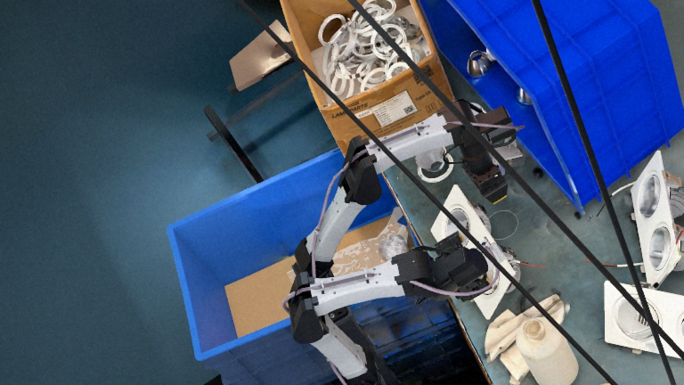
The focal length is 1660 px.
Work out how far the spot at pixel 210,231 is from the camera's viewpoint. 4.43 m
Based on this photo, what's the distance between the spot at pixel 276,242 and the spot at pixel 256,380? 0.44 m
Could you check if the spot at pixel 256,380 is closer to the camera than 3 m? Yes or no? no
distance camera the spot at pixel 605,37 3.41 m
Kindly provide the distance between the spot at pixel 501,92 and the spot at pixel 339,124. 0.40 m
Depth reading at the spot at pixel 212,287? 4.49 m
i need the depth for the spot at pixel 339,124 3.91 m
